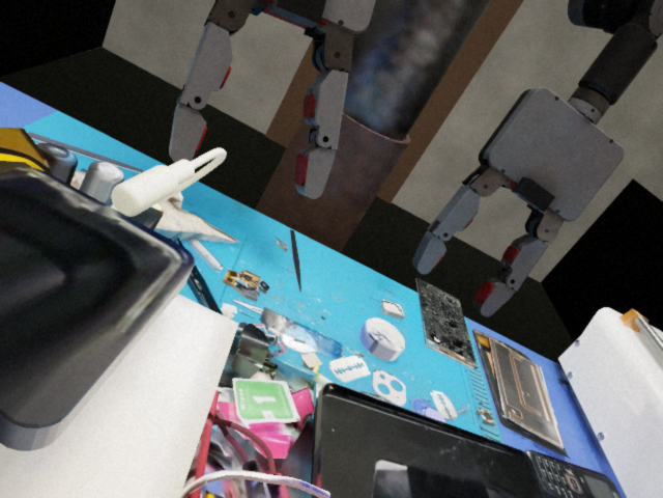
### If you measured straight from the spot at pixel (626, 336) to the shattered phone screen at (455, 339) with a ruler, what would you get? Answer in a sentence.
The distance of the spot at pixel (626, 336) from the shattered phone screen at (455, 339) is about 198 millimetres.

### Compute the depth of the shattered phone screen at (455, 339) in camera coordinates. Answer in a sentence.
In this image, the depth of the shattered phone screen at (455, 339) is roughly 613 millimetres.

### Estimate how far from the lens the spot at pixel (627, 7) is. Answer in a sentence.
The spot at pixel (627, 7) appears at a camera distance of 634 millimetres.

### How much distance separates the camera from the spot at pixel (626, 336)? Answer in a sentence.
The spot at pixel (626, 336) is at a depth of 606 millimetres.

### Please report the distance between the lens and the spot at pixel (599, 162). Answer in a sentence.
The spot at pixel (599, 162) is at a depth of 647 millimetres.

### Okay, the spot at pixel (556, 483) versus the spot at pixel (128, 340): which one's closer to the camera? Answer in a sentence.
Looking at the spot at pixel (556, 483) and the spot at pixel (128, 340), the camera sits closer to the spot at pixel (128, 340).

